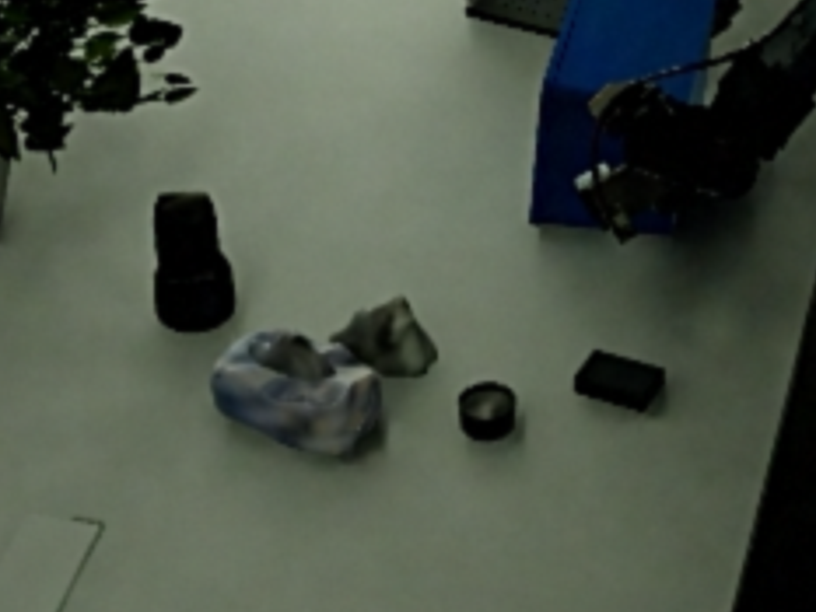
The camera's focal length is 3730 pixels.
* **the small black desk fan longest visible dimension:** 0.14 m
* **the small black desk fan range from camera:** 3.62 m
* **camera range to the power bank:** 3.58 m
